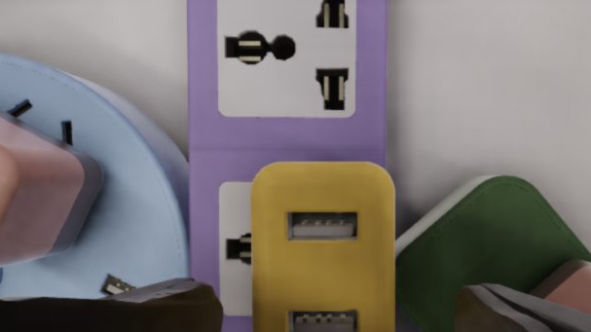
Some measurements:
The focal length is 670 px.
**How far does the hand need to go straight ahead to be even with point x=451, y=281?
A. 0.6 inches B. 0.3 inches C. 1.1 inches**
C

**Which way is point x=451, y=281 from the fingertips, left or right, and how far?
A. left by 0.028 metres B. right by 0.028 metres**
B

